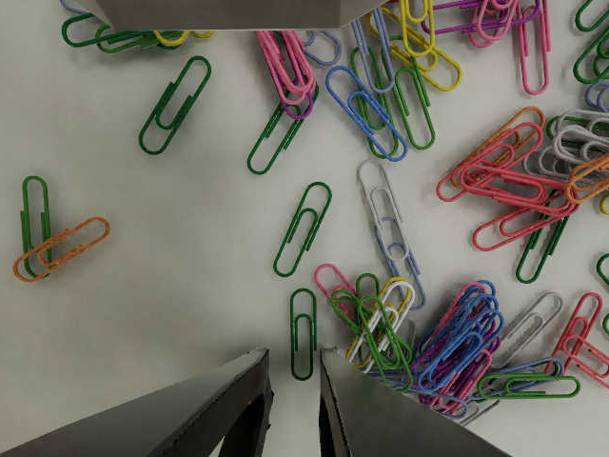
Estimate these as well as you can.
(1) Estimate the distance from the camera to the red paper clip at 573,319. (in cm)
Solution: ~9.7 cm
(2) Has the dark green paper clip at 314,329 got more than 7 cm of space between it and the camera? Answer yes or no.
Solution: yes
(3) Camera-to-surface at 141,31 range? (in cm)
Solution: ~8.4 cm
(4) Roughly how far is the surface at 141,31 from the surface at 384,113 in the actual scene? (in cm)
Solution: ~6.6 cm
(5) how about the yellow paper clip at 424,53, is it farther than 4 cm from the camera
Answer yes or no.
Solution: yes
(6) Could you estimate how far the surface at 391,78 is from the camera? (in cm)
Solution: ~8.6 cm
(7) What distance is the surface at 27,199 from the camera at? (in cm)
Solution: ~9.9 cm
